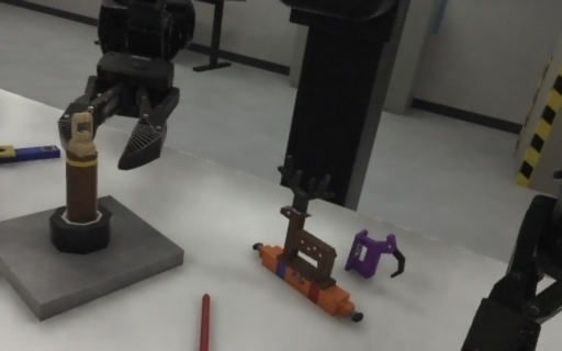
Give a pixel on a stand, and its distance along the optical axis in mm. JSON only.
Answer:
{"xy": [68, 269], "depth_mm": 362}

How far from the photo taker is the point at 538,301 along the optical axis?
20.0 cm

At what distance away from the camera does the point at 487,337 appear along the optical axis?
0.637 feet

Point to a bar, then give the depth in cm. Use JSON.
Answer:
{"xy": [336, 295], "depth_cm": 38.7}

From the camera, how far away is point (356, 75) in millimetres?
875

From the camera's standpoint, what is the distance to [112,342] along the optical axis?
0.322m

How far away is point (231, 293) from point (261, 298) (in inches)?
1.04

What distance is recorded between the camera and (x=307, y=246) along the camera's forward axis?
0.398m

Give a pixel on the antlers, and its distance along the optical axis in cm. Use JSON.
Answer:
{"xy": [303, 203], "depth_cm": 39.5}

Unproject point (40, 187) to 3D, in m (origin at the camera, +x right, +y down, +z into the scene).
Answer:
(-0.261, 0.012, 0.505)

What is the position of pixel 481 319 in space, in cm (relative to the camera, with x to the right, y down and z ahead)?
(8.5, 6.2, 19.9)

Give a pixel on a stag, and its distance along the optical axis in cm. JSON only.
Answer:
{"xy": [294, 242], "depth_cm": 40.8}

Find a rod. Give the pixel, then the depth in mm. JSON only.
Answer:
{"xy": [204, 327], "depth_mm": 340}

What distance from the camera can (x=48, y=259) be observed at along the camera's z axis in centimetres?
37.0

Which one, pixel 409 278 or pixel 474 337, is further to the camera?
pixel 409 278

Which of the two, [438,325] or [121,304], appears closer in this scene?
[121,304]

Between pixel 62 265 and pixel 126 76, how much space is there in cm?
22.2

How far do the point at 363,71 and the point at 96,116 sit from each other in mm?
543

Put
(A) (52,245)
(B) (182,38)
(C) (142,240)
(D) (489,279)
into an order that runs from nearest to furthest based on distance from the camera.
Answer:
(A) (52,245) < (C) (142,240) < (D) (489,279) < (B) (182,38)

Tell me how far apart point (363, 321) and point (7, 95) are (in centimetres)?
68.8

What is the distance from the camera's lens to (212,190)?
569 mm

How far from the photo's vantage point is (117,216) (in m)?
0.446

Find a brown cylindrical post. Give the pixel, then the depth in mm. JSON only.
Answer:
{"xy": [85, 155], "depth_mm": 365}
